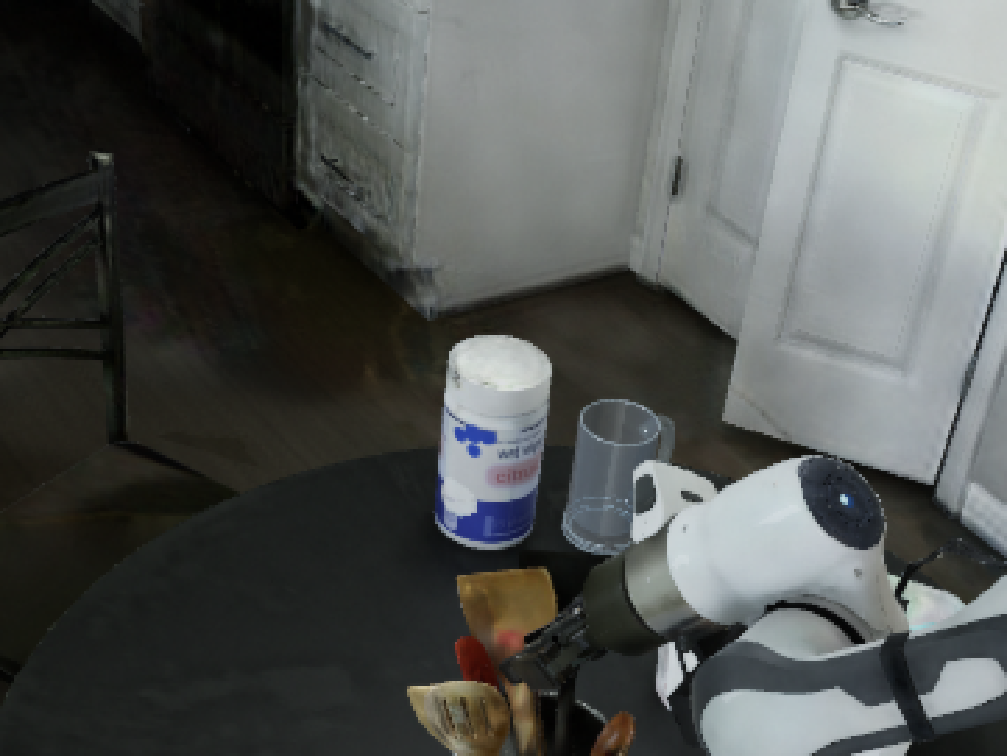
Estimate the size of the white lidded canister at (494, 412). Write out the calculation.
True size ≈ 23.2 cm
Endpoints: (482, 549), (502, 335)
Size in the image = √((502 - 482)² + (549 - 335)²) = 215 px
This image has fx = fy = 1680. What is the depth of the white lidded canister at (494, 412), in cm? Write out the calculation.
Depth = focal length · true size / size in the image = 1680 · 23.2 / 215 = 181.3 cm
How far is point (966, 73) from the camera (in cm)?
289.5
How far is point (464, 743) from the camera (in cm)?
128.9
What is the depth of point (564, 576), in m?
1.397
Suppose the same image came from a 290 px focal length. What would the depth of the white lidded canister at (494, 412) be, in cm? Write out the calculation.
Depth = focal length · true size / size in the image = 290 · 23.2 / 215 = 31.3 cm
